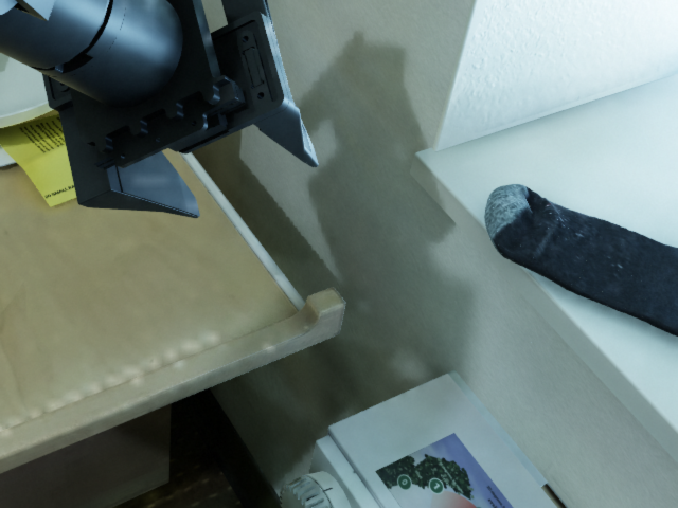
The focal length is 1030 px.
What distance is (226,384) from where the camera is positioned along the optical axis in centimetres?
133.0

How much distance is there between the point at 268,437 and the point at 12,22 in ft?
3.029

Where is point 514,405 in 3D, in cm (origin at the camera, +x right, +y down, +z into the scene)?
(13.4, 11.6, 79.0)

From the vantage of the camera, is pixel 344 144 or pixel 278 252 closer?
pixel 344 144

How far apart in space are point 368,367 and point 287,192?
18.8 cm

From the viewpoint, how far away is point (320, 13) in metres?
0.854

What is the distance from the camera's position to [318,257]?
3.264ft

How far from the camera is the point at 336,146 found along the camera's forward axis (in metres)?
0.899

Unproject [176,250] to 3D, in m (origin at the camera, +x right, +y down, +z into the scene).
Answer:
(-0.123, -0.003, 0.778)

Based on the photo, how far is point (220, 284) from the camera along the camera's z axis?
2.495ft

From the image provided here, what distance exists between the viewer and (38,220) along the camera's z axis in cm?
78.1

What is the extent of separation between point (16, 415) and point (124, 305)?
11.4 cm

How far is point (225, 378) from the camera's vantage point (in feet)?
2.351

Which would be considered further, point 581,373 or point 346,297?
point 346,297

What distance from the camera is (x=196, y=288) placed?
0.755m

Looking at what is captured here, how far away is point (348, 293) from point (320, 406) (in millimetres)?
186

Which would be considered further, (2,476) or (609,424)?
(2,476)
